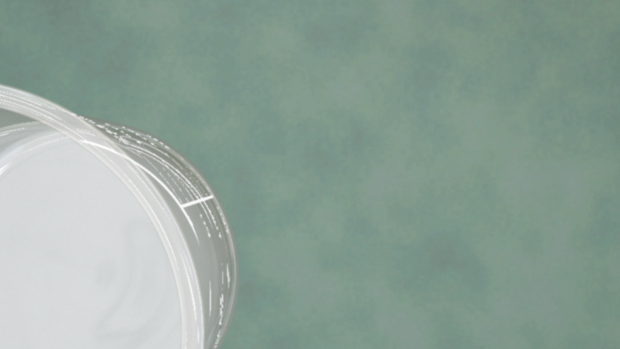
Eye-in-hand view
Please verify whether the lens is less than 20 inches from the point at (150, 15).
yes

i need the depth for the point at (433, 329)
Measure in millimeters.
245 millimeters

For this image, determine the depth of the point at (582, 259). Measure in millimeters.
245 millimeters

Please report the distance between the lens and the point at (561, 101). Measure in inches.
9.6 inches

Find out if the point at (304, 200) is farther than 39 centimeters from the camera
no

